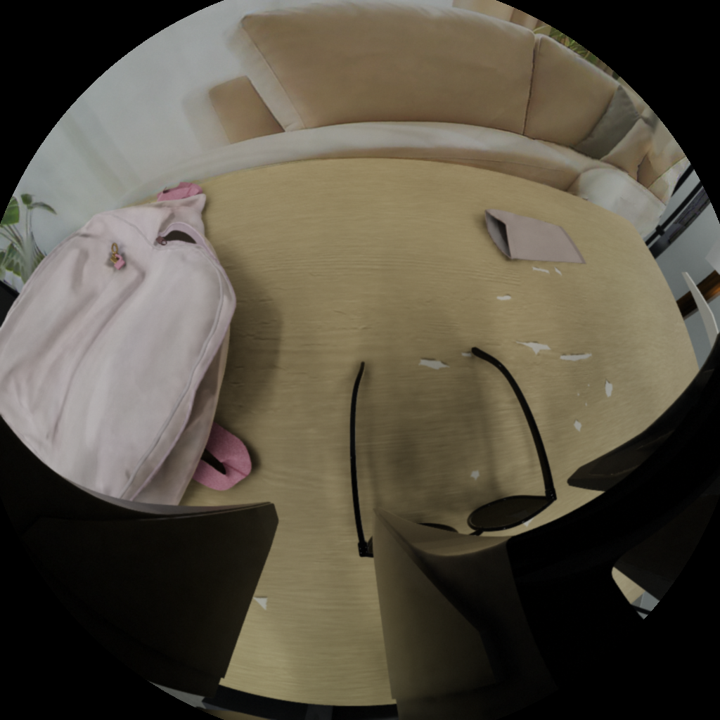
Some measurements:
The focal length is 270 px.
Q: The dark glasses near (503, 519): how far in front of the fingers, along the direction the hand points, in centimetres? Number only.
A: 3.9
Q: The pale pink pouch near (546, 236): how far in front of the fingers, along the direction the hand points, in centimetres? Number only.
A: 25.6
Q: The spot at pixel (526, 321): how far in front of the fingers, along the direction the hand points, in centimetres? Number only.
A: 18.0
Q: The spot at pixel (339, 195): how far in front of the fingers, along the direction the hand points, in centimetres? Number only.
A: 30.0
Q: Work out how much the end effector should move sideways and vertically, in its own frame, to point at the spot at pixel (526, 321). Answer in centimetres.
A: 19.6 right / 5.2 up
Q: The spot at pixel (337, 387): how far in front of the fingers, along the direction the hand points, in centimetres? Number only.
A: 13.9
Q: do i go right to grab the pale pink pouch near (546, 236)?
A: Yep.
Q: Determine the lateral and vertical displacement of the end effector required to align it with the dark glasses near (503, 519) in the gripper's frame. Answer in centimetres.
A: 11.8 right / 7.0 down
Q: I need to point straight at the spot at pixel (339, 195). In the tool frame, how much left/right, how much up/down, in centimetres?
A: 1.4 left / 21.0 up
